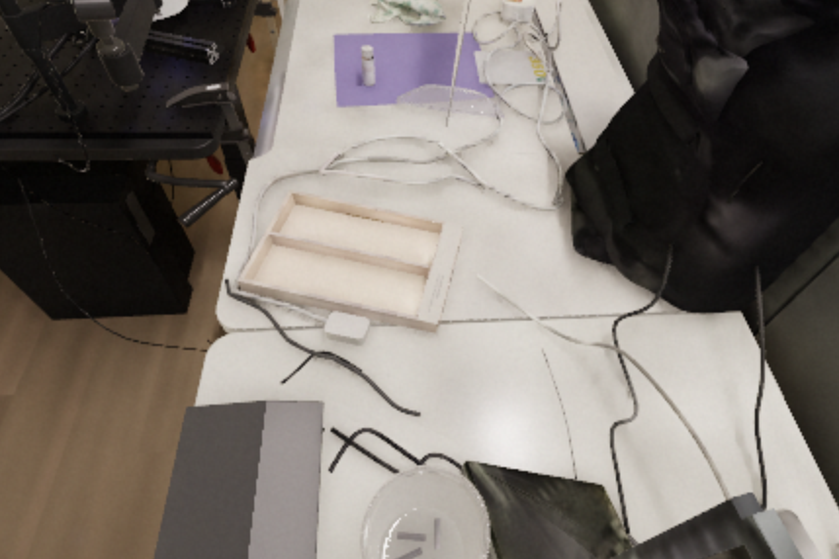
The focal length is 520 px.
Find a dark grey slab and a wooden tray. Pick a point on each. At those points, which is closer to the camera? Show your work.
Dark grey slab: pixel (235, 460), depth ≈ 54.2 cm
Wooden tray: pixel (331, 276), depth ≈ 75.6 cm
Comparison: 54.2 < 75.6
Answer: dark grey slab
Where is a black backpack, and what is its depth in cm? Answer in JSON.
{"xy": [767, 36], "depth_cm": 51.1}
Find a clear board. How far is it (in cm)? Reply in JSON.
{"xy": [433, 94], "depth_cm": 98.5}
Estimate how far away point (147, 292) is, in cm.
139.4
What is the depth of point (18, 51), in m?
0.966
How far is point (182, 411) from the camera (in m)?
1.327
